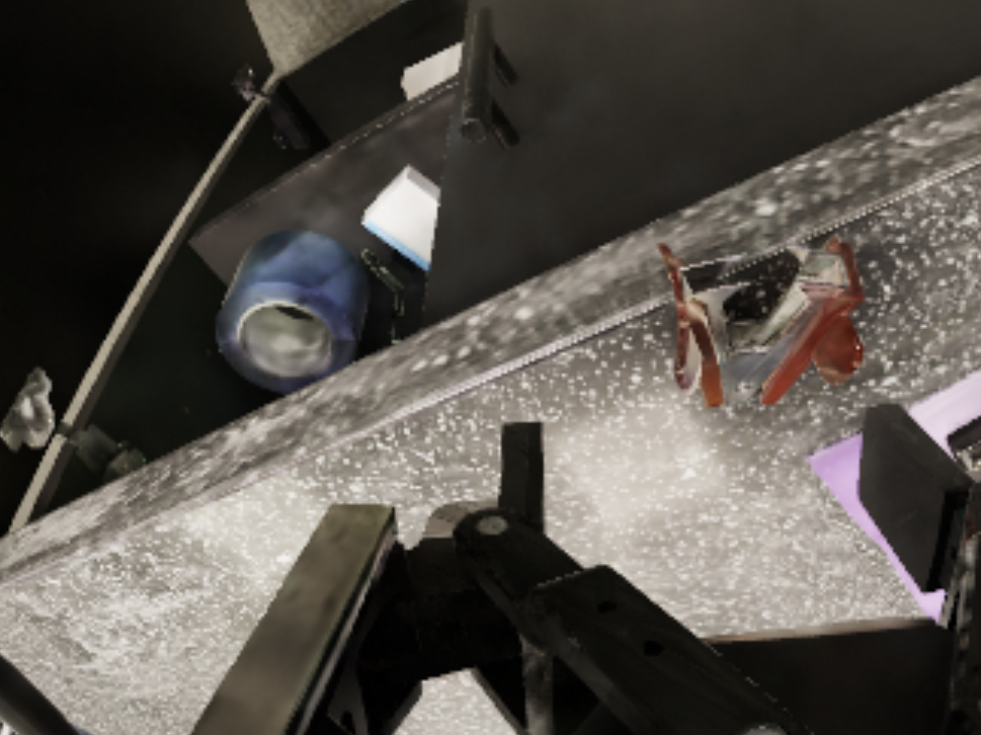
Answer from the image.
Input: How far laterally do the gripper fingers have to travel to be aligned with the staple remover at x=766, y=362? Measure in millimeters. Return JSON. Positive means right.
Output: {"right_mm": 24}
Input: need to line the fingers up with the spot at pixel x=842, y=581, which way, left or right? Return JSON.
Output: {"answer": "right"}
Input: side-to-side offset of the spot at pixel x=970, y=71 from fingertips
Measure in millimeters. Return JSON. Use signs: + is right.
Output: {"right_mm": 107}
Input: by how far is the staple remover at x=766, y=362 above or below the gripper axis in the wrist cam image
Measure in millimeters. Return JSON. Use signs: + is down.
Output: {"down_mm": -4}
